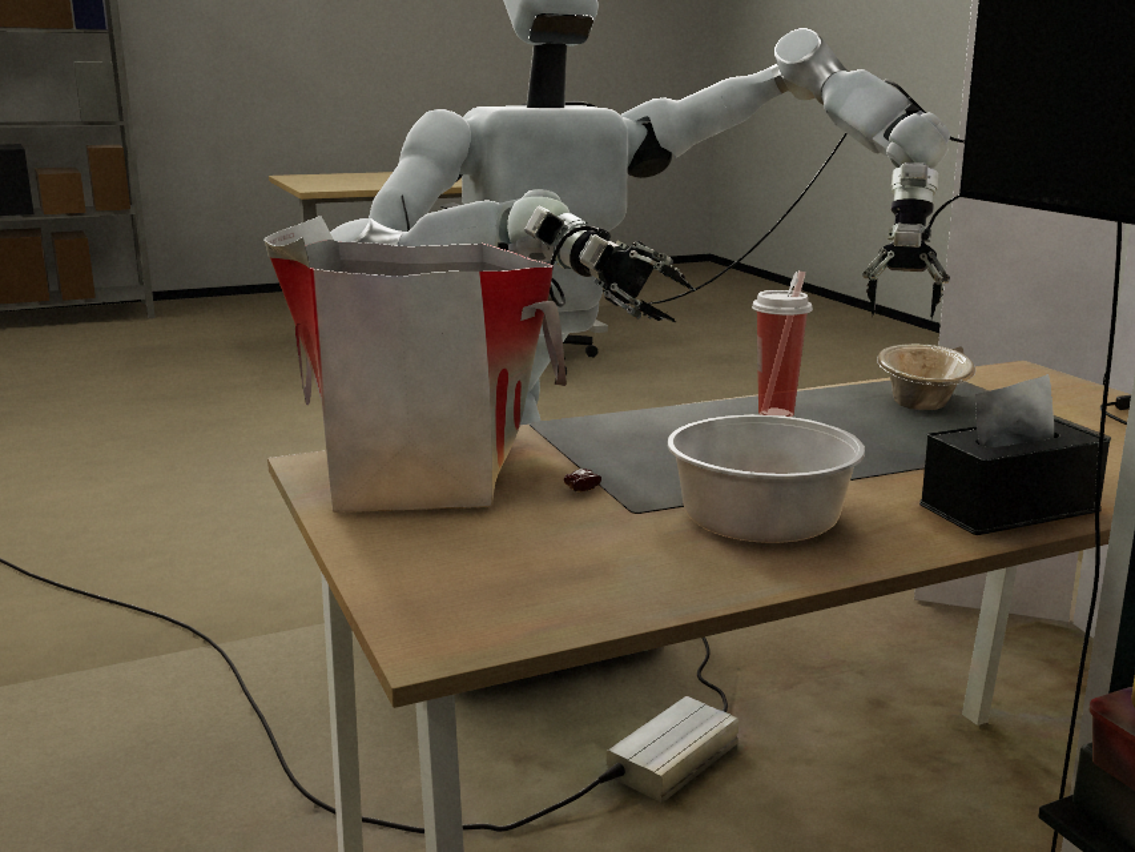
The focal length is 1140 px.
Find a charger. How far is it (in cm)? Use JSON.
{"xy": [689, 728], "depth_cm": 219.0}
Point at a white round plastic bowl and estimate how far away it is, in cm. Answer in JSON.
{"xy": [812, 481], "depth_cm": 130.6}
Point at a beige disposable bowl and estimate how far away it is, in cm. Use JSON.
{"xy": [921, 378], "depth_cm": 179.2}
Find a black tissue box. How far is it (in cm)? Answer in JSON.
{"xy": [999, 477], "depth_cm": 136.1}
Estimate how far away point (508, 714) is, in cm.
233.3
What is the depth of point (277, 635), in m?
2.632
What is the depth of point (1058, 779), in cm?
214.8
